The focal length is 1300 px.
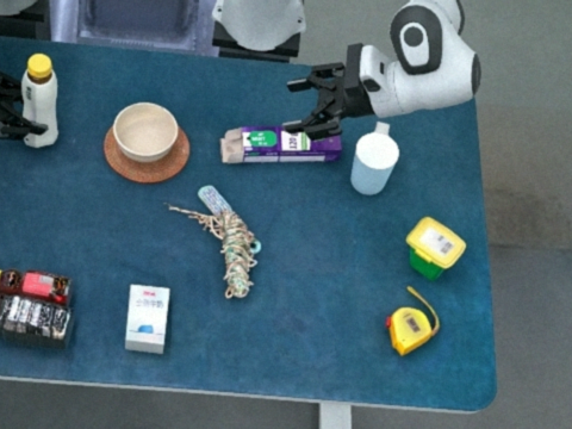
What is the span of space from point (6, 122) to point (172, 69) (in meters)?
0.373

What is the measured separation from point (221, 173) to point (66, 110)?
317 millimetres

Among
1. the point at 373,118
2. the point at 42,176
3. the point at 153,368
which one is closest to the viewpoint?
the point at 153,368

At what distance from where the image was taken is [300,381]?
222.1 cm

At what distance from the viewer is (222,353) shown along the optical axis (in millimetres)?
2231

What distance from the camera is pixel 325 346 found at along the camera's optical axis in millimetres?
2262

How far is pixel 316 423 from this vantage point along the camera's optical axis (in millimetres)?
2954

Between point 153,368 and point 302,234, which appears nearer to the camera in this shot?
point 153,368

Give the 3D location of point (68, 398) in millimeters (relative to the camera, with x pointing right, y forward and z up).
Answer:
(-485, 2912, -411)

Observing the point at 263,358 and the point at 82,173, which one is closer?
the point at 263,358

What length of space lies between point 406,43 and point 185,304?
0.595 m

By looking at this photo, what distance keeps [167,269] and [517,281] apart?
1.199 metres

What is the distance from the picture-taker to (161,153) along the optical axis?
2.349 meters

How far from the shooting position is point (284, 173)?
2433 millimetres

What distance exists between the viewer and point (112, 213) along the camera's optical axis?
2.344 m

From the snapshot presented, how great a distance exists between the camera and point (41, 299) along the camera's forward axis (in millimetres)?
2193

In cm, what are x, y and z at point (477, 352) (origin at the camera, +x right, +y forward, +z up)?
(33.6, 229.2, -24.2)
